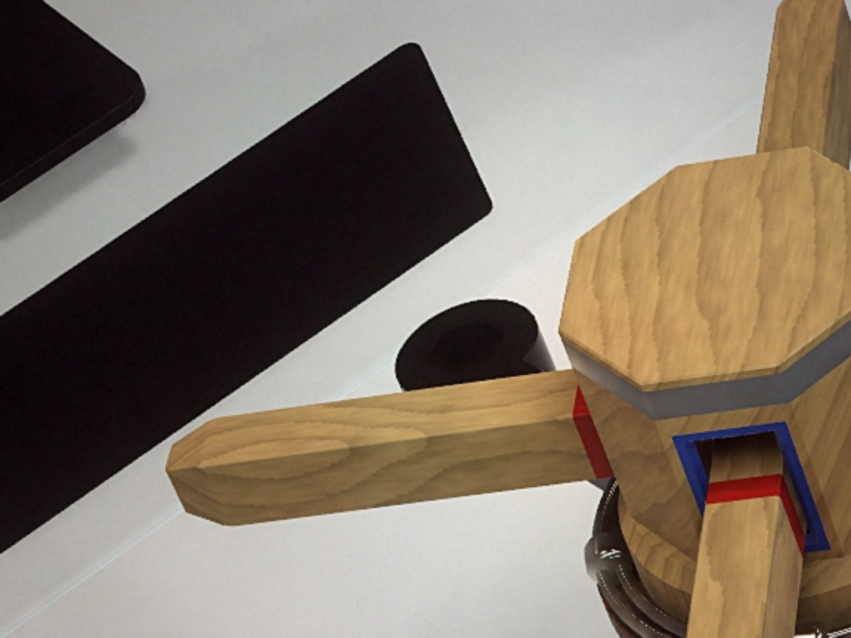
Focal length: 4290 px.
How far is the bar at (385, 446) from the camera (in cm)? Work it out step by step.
True size ≈ 1.5 cm
Endpoints: (379, 396), (394, 504)
Apparent size = √((394 - 379)² + (504 - 396)²) = 109 px
Depth = focal length × true size / apparent size = 4290 × 1.5 / 109 = 59.0 cm
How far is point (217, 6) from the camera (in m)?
0.936
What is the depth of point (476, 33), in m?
0.904
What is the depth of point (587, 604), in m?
0.758
